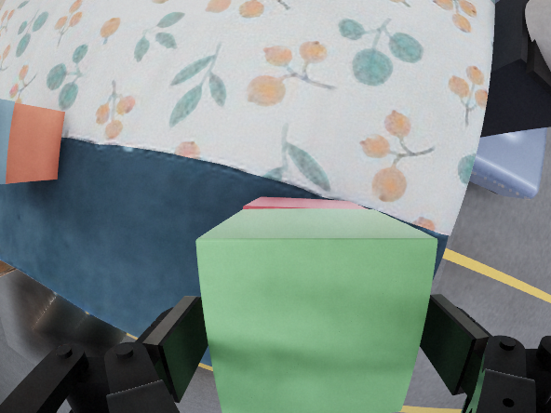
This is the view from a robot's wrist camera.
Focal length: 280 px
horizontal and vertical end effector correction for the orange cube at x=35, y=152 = 248 mm to the left, 97 mm up.
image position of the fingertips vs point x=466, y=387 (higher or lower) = Higher.
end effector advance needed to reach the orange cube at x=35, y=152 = 77 mm.
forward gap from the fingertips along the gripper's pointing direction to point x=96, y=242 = 112 mm.
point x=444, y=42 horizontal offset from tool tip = 126 mm to the right.
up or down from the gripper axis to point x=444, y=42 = Up.
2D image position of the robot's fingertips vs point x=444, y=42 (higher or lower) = Lower.
